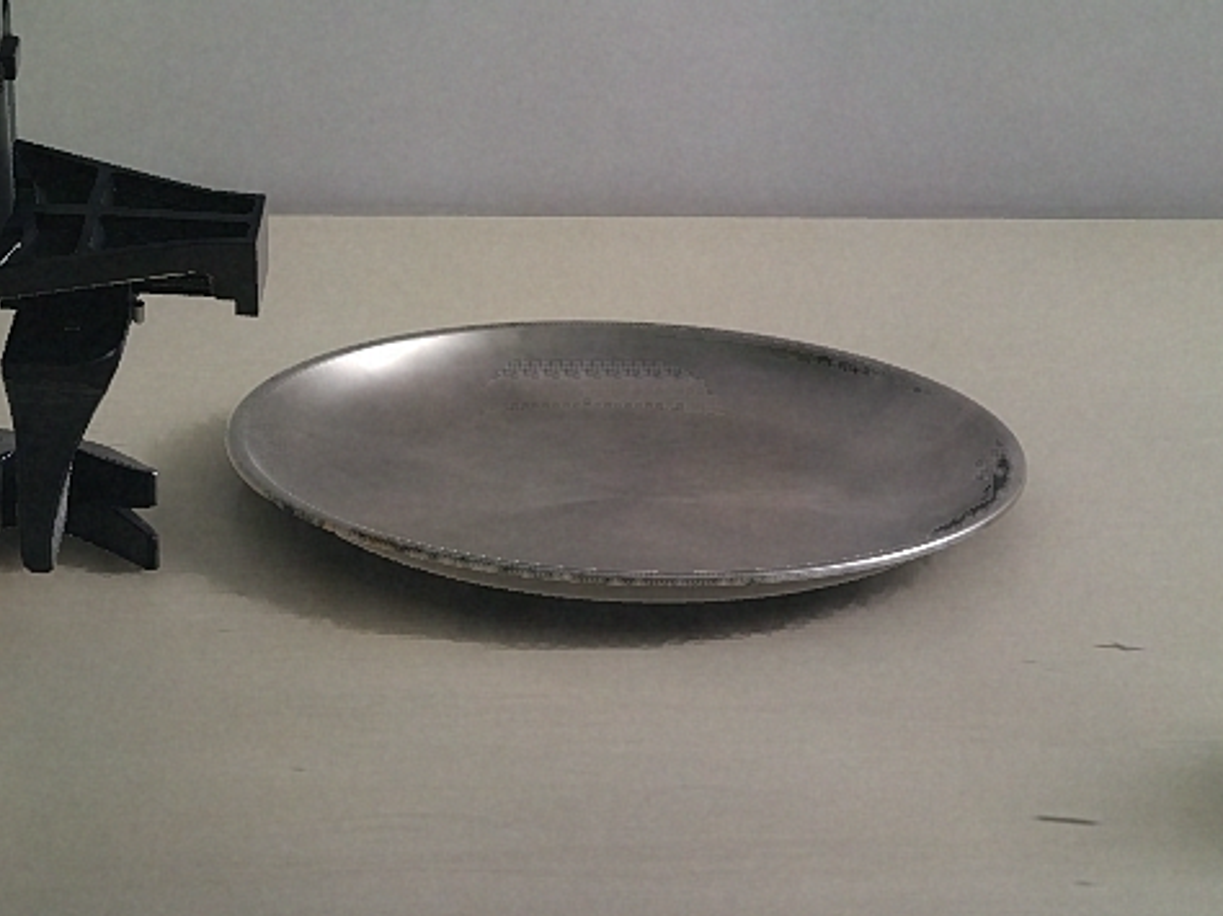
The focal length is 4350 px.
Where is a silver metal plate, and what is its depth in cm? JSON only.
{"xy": [741, 465], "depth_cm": 113.7}
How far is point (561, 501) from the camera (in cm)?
110.4
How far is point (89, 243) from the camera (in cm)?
92.4
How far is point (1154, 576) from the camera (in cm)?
107.2
